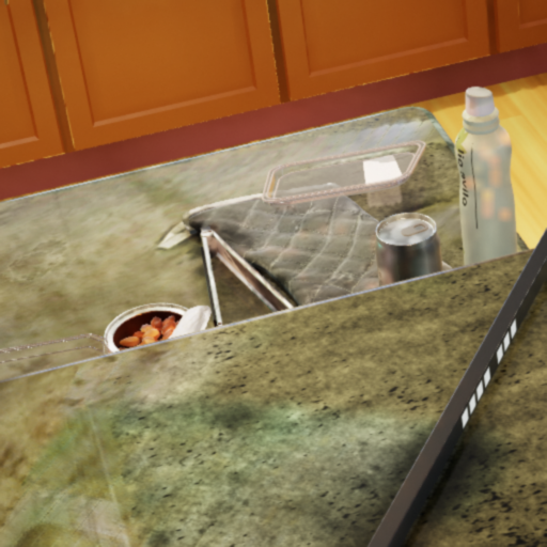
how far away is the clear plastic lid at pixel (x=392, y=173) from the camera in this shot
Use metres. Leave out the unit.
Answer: 1.93
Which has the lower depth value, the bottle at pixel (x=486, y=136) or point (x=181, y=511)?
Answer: point (x=181, y=511)
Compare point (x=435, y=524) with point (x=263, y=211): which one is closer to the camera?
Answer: point (x=435, y=524)
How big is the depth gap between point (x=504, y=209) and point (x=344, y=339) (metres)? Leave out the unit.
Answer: 0.27
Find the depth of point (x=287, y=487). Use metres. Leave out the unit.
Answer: 1.31
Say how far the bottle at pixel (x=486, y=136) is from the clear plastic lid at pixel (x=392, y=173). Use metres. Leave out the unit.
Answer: 0.26
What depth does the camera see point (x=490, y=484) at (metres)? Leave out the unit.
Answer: 1.29
